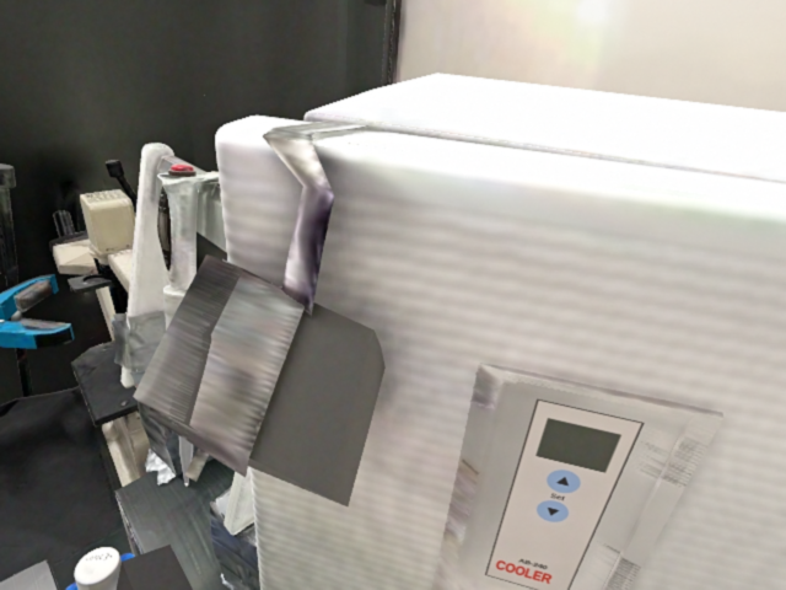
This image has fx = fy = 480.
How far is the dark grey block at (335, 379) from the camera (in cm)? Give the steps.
Physical span ≈ 5.7 cm
Endpoints: (297, 485), (356, 322)
Span in pixels = √((356 - 297)² + (485 - 322)²) = 173 px
Depth = focal length × physical span / span in pixels = 480 × 5.7 / 173 = 15.8 cm
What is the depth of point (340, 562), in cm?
28.6
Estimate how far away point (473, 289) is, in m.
0.185
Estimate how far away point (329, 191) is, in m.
0.170
